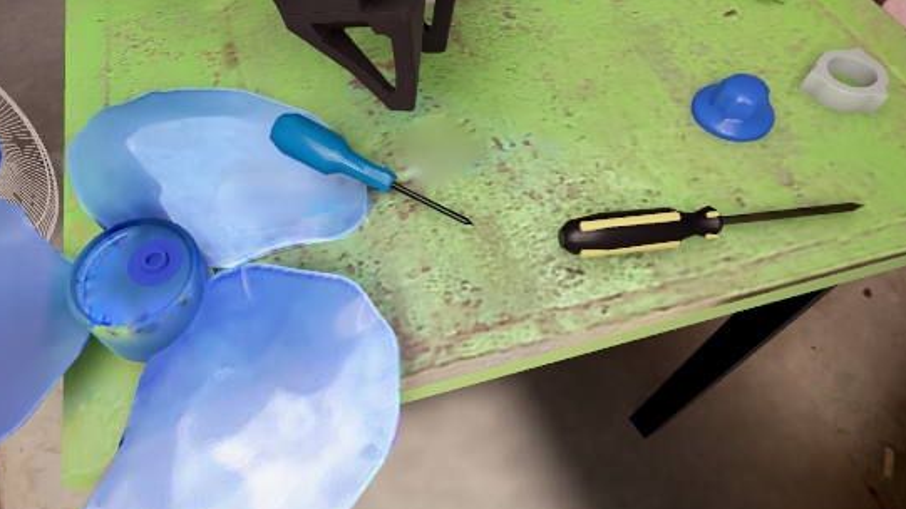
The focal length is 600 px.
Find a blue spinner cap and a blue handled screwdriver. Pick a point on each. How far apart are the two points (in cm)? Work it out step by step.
Blue spinner cap: at (751, 109), depth ≈ 41.4 cm
Blue handled screwdriver: at (319, 146), depth ≈ 40.0 cm
Difference in the image plane ≈ 29.6 cm
Depth difference = 41.4 - 40.0 = 1.4 cm
Straight-line distance = sqrt(difference in the image plane^2 + depth difference^2) = sqrt(29.6^2 + 1.4^2) = 29.6 cm
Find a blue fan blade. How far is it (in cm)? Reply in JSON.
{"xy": [230, 446], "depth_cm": 31.3}
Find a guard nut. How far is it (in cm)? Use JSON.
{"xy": [873, 99], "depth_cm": 42.4}
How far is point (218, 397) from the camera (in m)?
0.33
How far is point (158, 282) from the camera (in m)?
0.34
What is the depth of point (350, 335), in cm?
33.0
